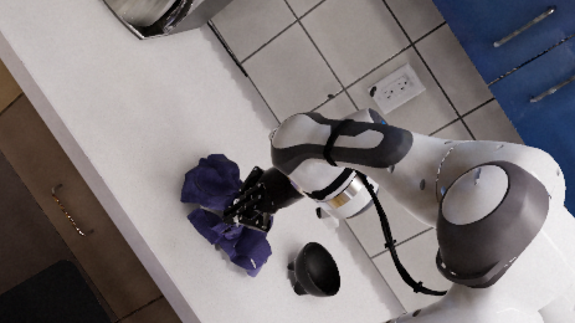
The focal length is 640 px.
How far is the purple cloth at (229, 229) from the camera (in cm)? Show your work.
Physical size ≈ 25.4 cm
Edge pixels: (198, 161), (252, 278)
Size in the image = √((252 - 198)² + (278 - 161)²) = 129 px
Depth = focal length × physical size / size in the image = 640 × 25.4 / 129 = 126.0 cm
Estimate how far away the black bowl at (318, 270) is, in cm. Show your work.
Physical size ≈ 11.3 cm
Edge pixels: (306, 244), (321, 298)
Size in the image = √((321 - 306)² + (298 - 244)²) = 56 px
Depth = focal length × physical size / size in the image = 640 × 11.3 / 56 = 129.1 cm
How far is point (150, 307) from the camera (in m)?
1.17
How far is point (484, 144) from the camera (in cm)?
70.4
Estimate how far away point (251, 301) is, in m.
1.22
